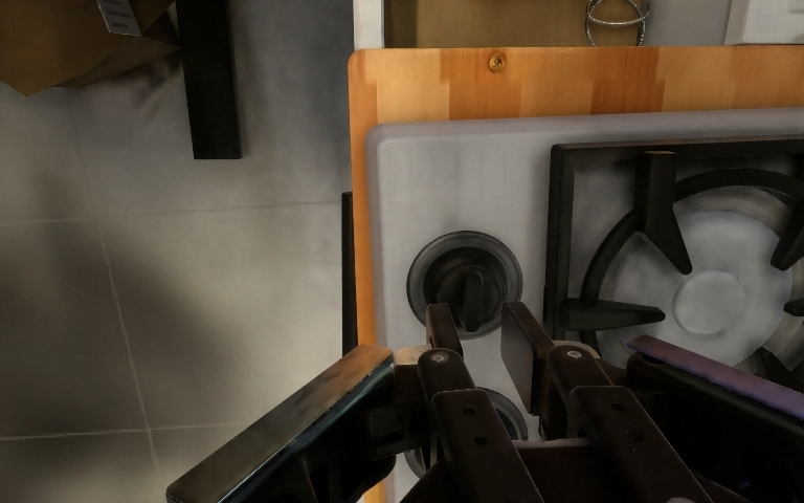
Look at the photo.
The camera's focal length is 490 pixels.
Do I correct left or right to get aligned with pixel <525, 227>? Right, that's it.
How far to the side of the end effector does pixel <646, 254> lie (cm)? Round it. About 8 cm to the right, I think.
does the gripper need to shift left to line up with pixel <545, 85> Nope.
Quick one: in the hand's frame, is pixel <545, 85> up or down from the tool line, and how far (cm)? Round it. Move the gripper 8 cm up.
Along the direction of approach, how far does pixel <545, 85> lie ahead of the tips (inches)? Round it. Approximately 2 in.
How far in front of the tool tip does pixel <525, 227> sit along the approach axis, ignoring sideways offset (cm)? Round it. Looks like 4 cm.
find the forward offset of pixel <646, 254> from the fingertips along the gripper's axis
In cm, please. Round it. Looks like 4 cm.
